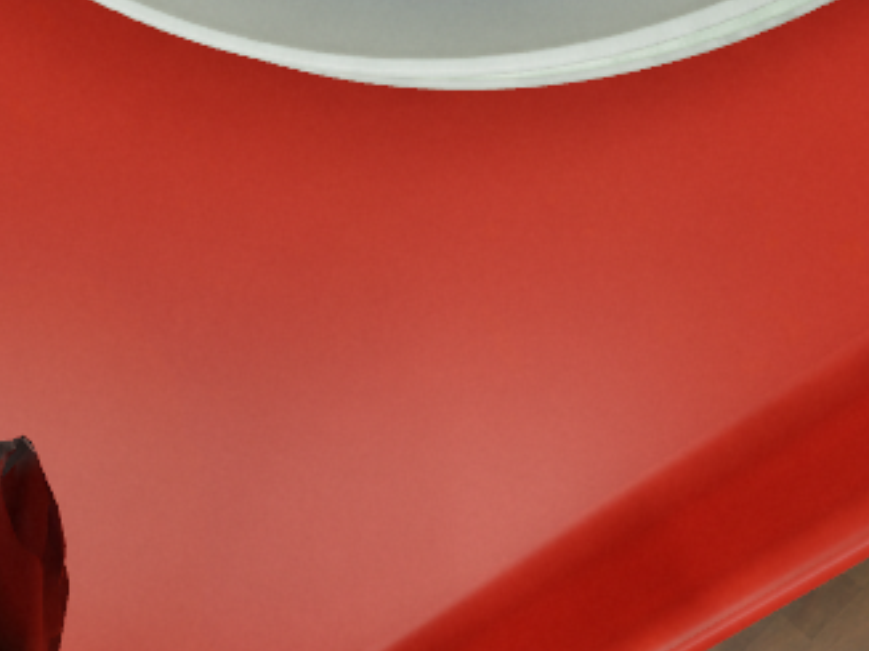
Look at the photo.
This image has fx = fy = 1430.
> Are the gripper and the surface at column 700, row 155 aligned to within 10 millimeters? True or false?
false
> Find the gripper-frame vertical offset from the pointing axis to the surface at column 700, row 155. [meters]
It's 0.021 meters down.
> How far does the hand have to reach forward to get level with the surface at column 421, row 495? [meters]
Still 0.071 meters.
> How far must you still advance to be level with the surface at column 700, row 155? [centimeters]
About 8.0 centimeters, forward only.
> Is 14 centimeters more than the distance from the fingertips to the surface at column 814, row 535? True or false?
true
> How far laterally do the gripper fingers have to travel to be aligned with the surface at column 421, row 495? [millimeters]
Best guess: 13 millimeters to the left.
